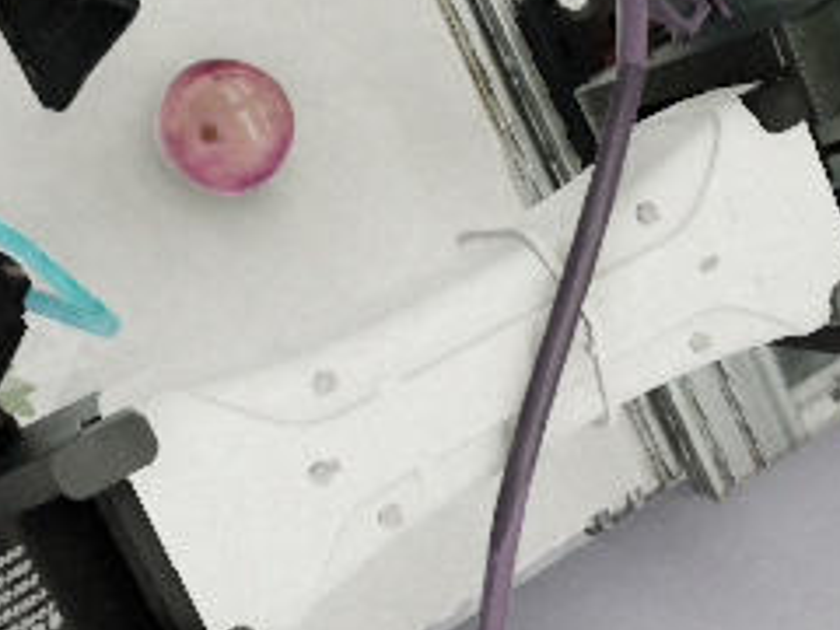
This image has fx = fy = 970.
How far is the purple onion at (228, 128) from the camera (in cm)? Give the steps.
Physical span ≈ 8.2 cm
Edges: (175, 75), (274, 174)
Apparent span = √((274 - 175)² + (174 - 75)²) = 140 px
Depth = focal length × physical span / apparent span = 970 × 8.2 / 140 = 56.8 cm
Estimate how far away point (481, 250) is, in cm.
23.8
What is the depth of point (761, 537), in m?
0.66
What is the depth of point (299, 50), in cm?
63.2
